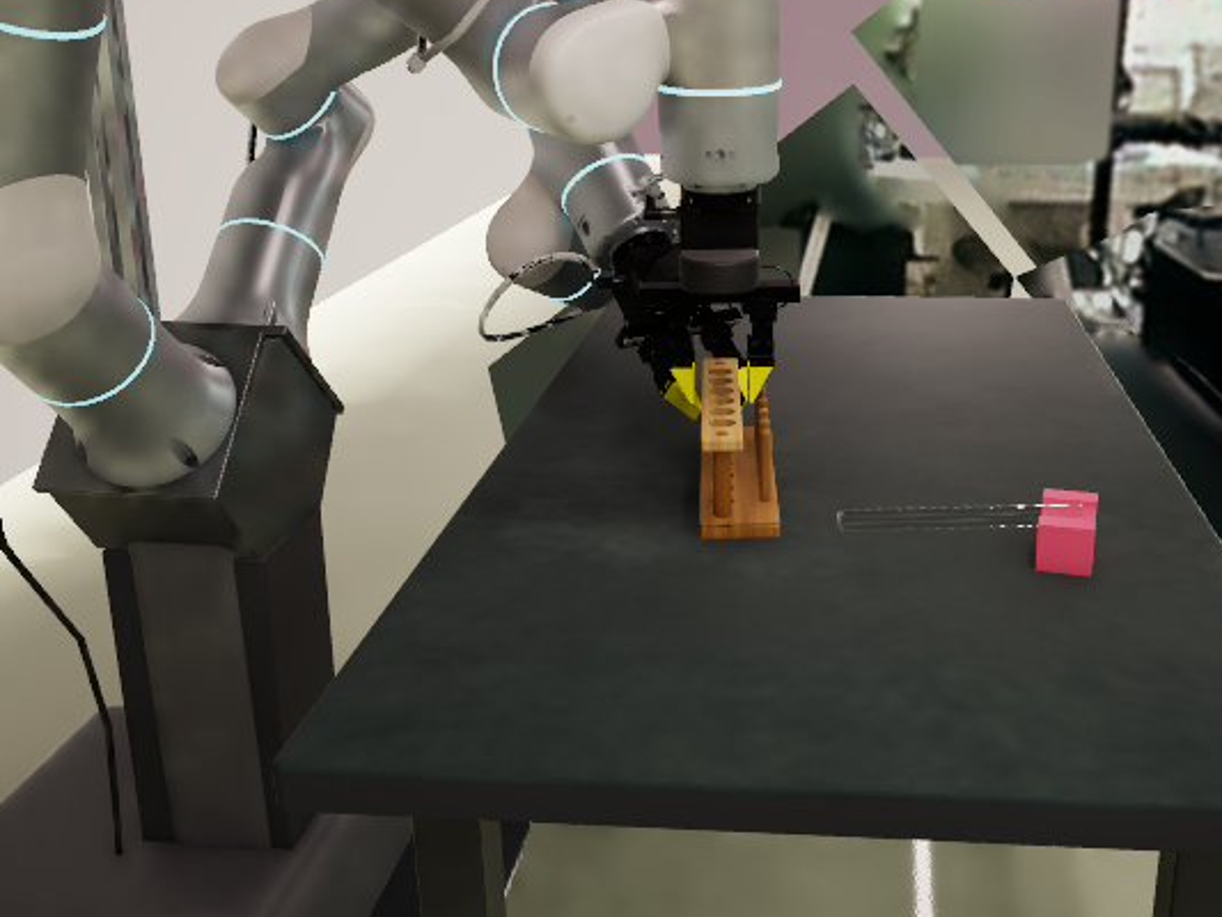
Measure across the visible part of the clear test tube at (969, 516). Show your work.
Actual size ≈ 19.6 cm
Endpoints: (837, 520), (1084, 514)
Apparent size = √((1084 − 837)² + (520 − 514)²) = 247 px
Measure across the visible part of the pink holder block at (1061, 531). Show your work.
Actual size ≈ 4.2 cm
Endpoints: (1036, 529), (1093, 534)
Apparent size = √((1093 − 1036)² + (534 − 529)²) = 57 px
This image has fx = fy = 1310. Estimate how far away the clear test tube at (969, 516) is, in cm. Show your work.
Distance = focal length × actual size ÷ apparent size = 1310 × 19.6 ÷ 247 = 104.0 cm
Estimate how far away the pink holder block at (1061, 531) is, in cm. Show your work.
Distance = focal length × actual size ÷ apparent size = 1310 × 4.2 ÷ 57 = 96.5 cm
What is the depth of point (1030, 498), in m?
1.158
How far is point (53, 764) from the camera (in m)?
1.669
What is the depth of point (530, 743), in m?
0.791
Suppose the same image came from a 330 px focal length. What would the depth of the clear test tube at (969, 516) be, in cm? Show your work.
Distance = focal length × actual size ÷ apparent size = 330 × 19.6 ÷ 247 = 26.2 cm
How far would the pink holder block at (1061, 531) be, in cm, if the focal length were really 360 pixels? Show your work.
Distance = focal length × actual size ÷ apparent size = 360 × 4.2 ÷ 57 = 26.5 cm
